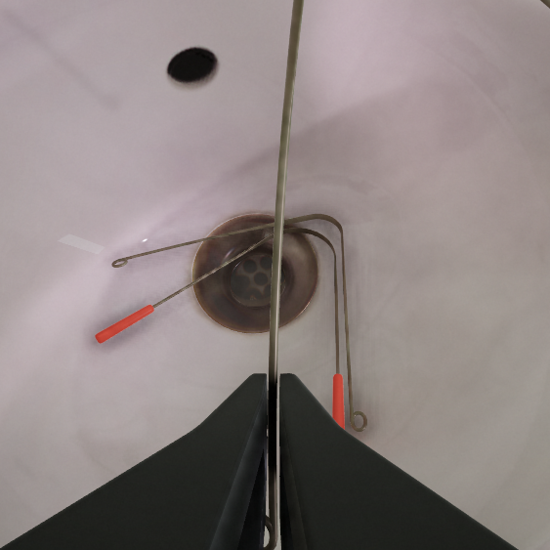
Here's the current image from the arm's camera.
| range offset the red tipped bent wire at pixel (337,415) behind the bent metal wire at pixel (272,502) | 0.133 m |
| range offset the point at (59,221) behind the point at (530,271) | 0.037 m |
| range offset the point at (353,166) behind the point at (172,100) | 0.051 m |
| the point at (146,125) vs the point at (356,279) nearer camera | The point at (146,125) |
